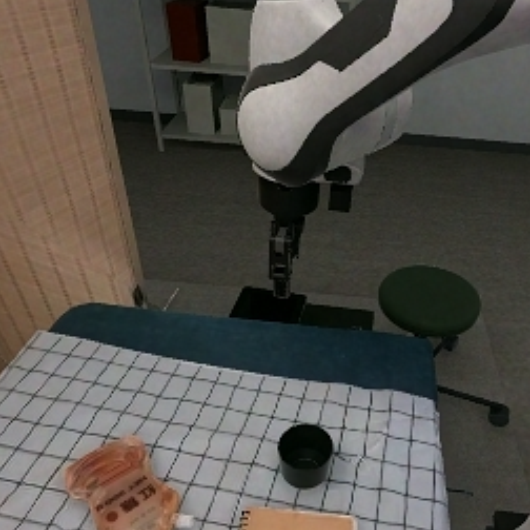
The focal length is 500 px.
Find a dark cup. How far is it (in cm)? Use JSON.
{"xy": [308, 453], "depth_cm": 73.2}
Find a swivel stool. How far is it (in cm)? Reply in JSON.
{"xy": [400, 293], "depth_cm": 151.0}
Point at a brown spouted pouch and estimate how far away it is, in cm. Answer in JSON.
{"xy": [112, 476], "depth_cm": 66.8}
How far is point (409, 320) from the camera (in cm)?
143.1
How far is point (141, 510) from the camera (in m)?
0.638
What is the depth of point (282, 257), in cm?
59.6
